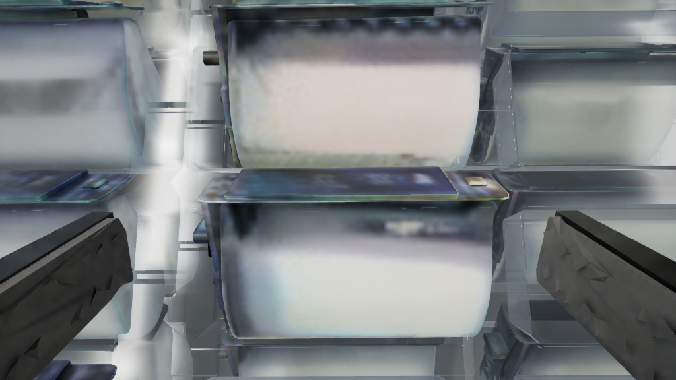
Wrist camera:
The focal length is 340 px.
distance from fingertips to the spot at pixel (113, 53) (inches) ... 3
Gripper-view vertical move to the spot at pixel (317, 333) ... down
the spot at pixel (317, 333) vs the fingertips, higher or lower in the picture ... lower
